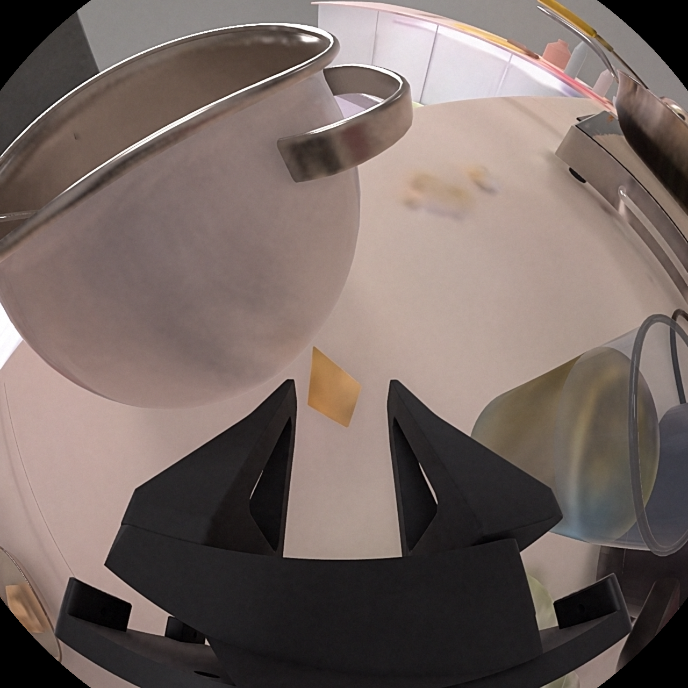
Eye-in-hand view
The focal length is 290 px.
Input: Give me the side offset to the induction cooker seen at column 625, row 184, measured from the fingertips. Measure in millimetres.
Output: right 276 mm
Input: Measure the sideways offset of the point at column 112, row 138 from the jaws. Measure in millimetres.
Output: left 98 mm
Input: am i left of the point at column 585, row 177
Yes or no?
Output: yes
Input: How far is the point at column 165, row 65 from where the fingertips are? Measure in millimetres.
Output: 150 mm
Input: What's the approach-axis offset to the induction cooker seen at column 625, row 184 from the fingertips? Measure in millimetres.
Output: 131 mm
